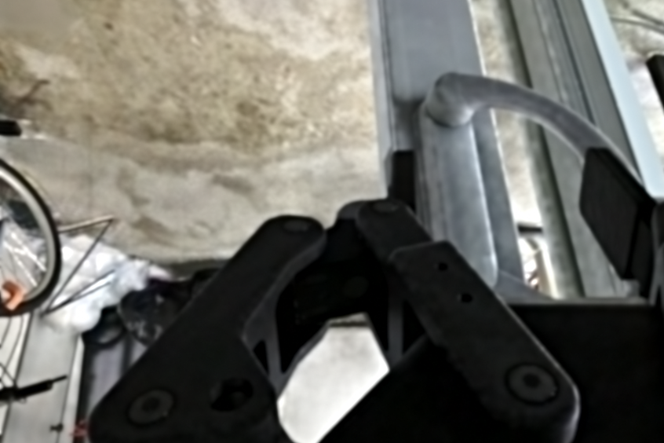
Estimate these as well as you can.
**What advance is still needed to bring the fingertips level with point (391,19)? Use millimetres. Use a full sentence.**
The approach-axis offset between the TCP and point (391,19) is 161 millimetres.

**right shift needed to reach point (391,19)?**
no

